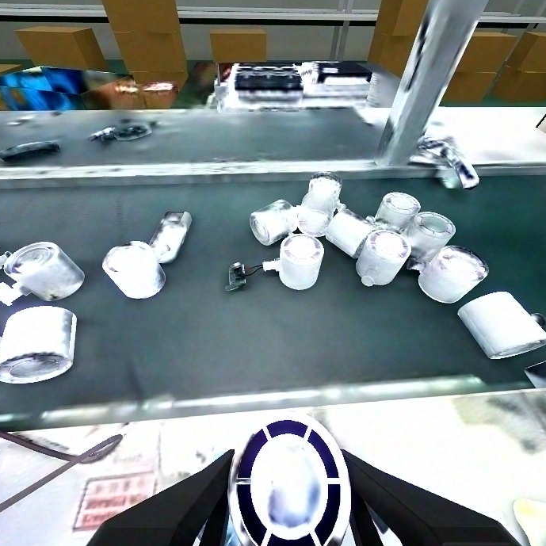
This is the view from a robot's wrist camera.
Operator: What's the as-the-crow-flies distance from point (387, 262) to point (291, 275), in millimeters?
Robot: 117mm
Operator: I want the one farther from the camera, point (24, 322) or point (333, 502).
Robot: Point (24, 322)
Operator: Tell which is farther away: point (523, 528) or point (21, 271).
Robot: Point (21, 271)
